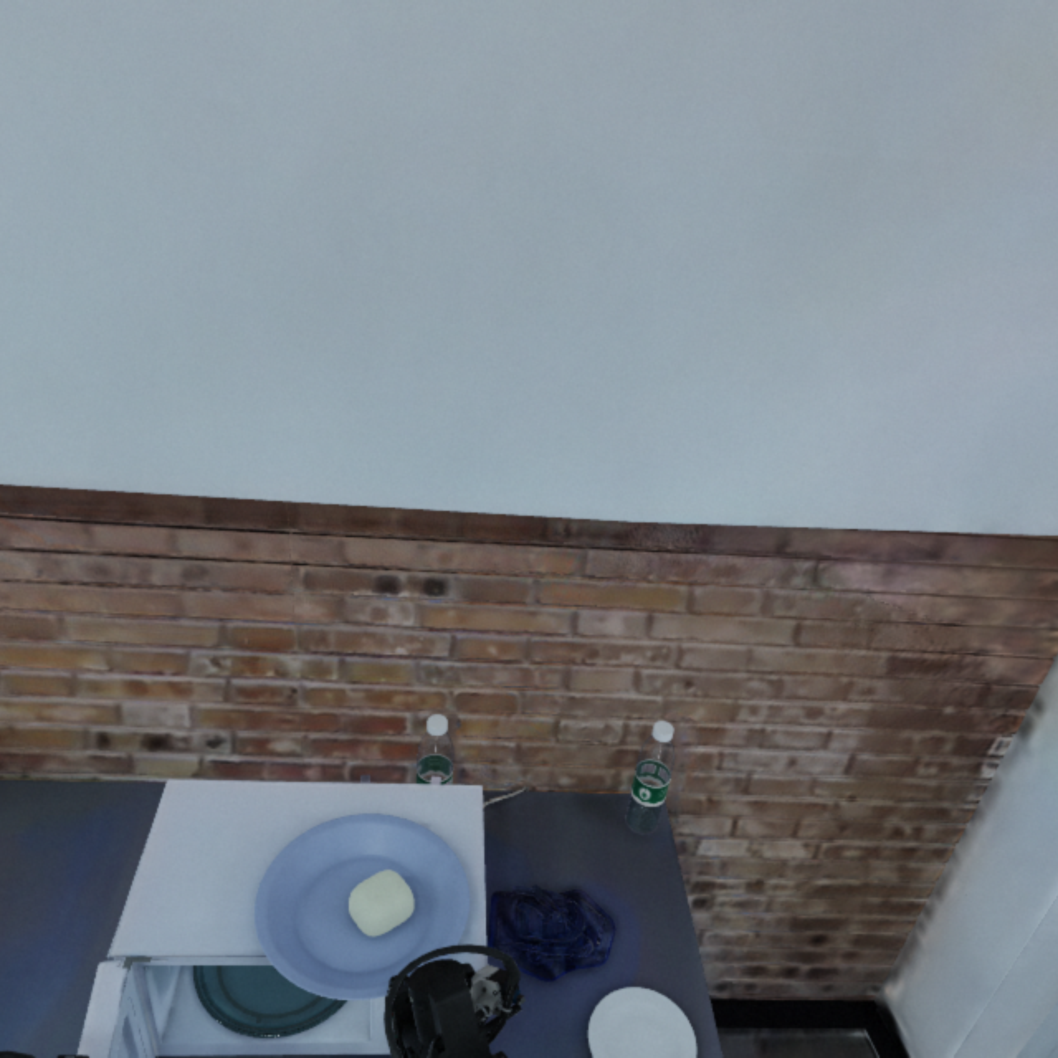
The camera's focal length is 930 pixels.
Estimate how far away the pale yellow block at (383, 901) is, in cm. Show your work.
Actual span ≈ 7.7 cm
Edge pixels: (354, 920), (407, 886)
Span in pixels = √((407 − 354)² + (920 − 886)²) = 63 px
Distance = focal length × actual span ÷ span in pixels = 930 × 7.7 ÷ 63 = 113.7 cm
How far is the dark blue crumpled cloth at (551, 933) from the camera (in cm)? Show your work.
Actual span ≈ 19.6 cm
Edge pixels: (489, 927), (612, 940)
Span in pixels = √((612 − 489)² + (940 − 927)²) = 124 px
Distance = focal length × actual span ÷ span in pixels = 930 × 19.6 ÷ 124 = 147.0 cm
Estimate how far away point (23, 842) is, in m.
1.543
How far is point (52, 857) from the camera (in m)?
1.524
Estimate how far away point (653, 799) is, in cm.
160.6
